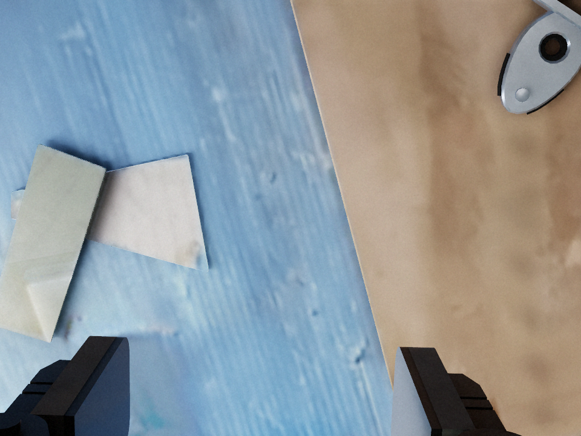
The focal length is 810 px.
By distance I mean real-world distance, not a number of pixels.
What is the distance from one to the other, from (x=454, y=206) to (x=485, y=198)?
0.010 m

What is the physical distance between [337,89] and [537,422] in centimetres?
13.5

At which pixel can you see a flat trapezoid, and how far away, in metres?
[129,222], 0.290 metres

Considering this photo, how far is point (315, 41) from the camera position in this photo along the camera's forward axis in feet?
0.837

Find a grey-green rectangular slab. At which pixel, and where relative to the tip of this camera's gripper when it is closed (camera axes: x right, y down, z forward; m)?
[16, 307], offset (-0.094, -0.001, 0.142)

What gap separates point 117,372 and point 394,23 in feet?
0.505

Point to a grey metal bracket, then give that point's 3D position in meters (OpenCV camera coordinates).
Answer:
[531, 62], at (0.075, -0.048, 0.250)

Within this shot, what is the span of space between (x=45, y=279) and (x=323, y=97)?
0.122 meters

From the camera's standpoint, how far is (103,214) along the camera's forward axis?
290mm

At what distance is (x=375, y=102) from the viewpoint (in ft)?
0.849

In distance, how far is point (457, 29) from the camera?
0.833 ft

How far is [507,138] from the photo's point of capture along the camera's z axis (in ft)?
0.855

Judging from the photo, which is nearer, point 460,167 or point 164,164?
point 460,167

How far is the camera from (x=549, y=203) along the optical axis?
26.5 cm

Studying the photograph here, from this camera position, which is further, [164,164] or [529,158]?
[164,164]

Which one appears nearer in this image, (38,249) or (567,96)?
(567,96)

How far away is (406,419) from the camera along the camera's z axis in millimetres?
140

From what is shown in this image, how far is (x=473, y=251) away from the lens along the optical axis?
268 mm

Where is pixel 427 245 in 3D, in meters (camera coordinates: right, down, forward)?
(0.046, 0.009, 0.268)

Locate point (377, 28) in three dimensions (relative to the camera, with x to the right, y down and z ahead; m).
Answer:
(0.028, -0.060, 0.254)
